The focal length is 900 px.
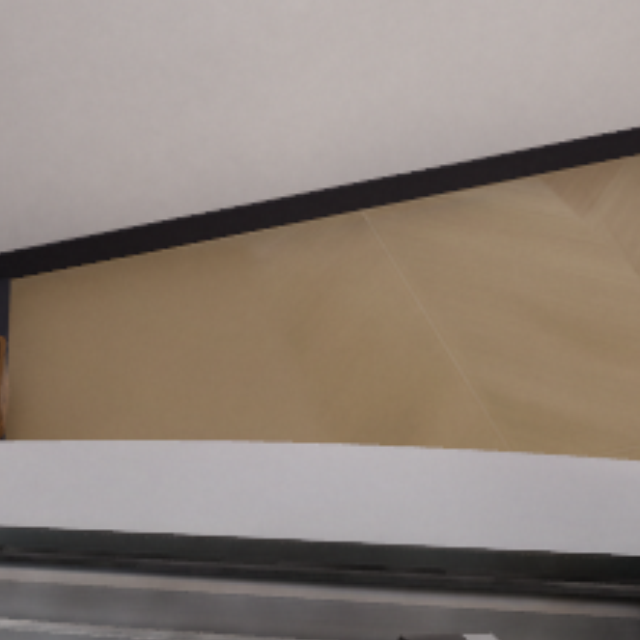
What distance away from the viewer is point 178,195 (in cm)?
187.1

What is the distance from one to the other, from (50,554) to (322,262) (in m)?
1.366

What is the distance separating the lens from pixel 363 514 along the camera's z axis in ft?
1.669

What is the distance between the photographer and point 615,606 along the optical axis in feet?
1.618

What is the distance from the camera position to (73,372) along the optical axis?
63.55 inches

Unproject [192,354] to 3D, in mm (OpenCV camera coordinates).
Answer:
(-237, 63, 1636)

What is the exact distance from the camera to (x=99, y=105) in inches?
67.46

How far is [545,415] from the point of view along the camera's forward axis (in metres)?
1.468

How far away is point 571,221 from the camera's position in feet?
6.274

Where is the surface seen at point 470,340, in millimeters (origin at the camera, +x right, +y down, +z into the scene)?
(257, 35, 1626)

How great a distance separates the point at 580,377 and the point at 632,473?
1.040 m

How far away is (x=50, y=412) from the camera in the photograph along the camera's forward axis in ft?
5.018

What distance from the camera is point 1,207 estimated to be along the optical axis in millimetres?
1778

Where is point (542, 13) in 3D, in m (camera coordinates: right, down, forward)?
(0.435, -0.612, 1.856)
